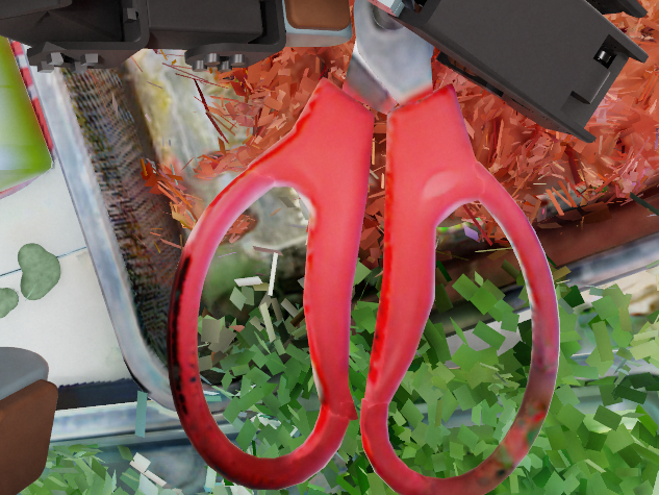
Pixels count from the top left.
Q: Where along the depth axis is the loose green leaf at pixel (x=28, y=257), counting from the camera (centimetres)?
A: About 38.2 centimetres.
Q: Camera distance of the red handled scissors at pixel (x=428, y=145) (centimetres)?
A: About 23.4 centimetres.
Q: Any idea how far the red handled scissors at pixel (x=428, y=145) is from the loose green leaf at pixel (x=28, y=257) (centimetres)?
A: About 21.4 centimetres.
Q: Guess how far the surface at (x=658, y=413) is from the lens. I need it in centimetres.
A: About 35.5 centimetres.
